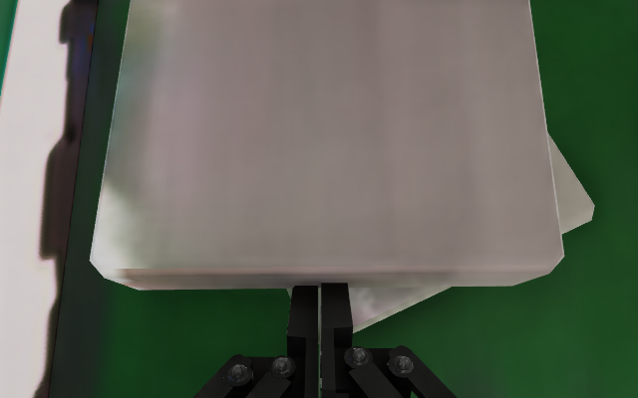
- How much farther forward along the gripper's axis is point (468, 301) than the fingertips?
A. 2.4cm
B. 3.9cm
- B.
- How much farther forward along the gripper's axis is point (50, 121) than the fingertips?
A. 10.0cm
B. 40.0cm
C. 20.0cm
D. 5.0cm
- A.
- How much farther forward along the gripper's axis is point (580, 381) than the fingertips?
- 1.6cm
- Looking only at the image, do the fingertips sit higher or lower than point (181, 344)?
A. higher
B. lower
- A.
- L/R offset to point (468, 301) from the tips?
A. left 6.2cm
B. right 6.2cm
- B.
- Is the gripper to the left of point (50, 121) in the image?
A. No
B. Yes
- A.
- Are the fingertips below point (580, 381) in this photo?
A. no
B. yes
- A.
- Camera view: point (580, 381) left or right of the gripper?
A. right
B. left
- A.
